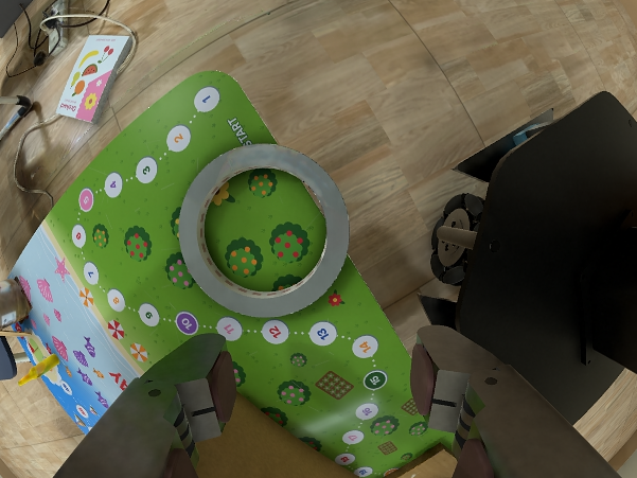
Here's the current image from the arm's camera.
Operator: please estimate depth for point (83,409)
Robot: Its depth is about 21.1 centimetres.
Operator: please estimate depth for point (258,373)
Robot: Its depth is about 20.5 centimetres.
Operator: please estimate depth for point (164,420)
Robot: Its depth is about 6.6 centimetres.
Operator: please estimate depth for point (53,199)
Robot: Its depth is about 45.9 centimetres.
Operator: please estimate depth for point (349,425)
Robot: Its depth is about 21.4 centimetres.
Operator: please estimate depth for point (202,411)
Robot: Its depth is about 9.7 centimetres.
